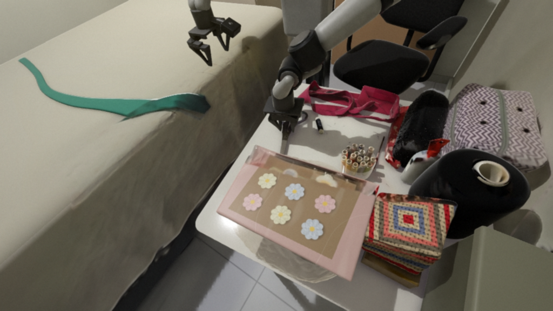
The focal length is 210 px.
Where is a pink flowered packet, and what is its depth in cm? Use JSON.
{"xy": [331, 227], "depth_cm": 34.7}
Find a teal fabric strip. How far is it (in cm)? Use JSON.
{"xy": [135, 103], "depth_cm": 79.1}
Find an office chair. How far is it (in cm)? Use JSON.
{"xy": [390, 69], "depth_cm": 116.6}
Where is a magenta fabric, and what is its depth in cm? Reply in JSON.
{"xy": [376, 97], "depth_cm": 67.9}
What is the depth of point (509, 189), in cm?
31.4
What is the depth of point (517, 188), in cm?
31.4
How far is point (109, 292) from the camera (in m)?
0.83
